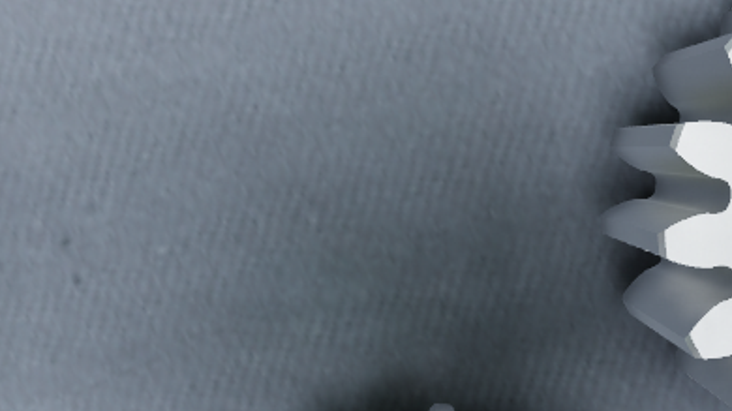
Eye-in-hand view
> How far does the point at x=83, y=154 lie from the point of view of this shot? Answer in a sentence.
Along the camera's viewing axis, the point at x=83, y=154 is 4.6 in out.
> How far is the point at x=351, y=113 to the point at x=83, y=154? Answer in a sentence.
In the real scene, the point at x=351, y=113 and the point at x=83, y=154 are separated by 1.1 in, point to point.
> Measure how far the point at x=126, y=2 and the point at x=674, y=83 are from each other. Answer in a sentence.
As the crow flies, the point at x=126, y=2 to the point at x=674, y=83 is 2.1 in.
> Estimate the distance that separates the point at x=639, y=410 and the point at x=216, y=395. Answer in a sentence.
distance from the point at x=639, y=410 to the point at x=216, y=395 is roughly 1.7 in
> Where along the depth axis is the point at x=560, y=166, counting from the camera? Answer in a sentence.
From the viewpoint of this photo, the point at x=560, y=166 is 4.6 in away.
